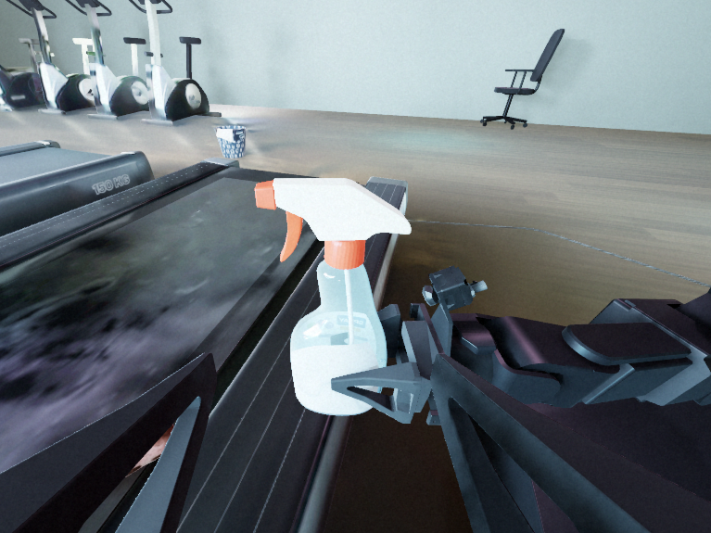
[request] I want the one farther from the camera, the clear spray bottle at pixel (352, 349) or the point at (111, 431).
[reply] It's the clear spray bottle at pixel (352, 349).
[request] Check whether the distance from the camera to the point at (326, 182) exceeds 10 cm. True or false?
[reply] True
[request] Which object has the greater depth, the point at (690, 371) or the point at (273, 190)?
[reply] The farther one is the point at (690, 371).
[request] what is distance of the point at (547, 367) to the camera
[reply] Maybe 27.4 cm.
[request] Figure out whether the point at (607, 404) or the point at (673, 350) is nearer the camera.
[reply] Going with the point at (673, 350).
